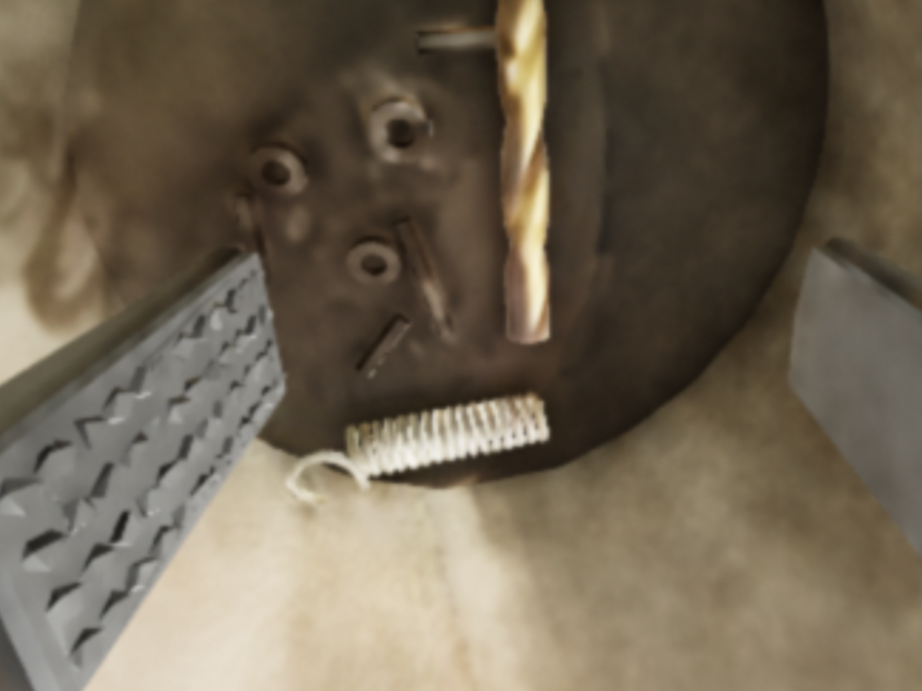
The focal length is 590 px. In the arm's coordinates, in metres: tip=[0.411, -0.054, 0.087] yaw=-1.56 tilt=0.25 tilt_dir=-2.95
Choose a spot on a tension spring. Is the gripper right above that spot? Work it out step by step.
Tension spring: pixel (479, 422)
Where the gripper would land: (523, 190)
Error right in the image ~ -0.013 m
Error up in the image ~ -0.050 m
Image right, in the arm's axes = (cos(yaw), sin(yaw)) = (cos(-1.56), sin(-1.56)) = (0.011, -1.000)
Image up, in the arm's axes = (-sin(yaw), cos(yaw)) = (1.000, 0.011)
Move = error right * image right + error up * image up = -0.013 * (0.011, -1.000) + (-0.050) * (1.000, 0.011) = (-0.050, 0.012) m
Target = tip + move = (0.411, -0.054) + (-0.050, 0.012) = (0.361, -0.042) m
Distance to move = sqrt((-0.050)**2 + 0.012**2) = 0.051 m
Lined up (within 0.02 m)? 0.051 >= 0.02, so no
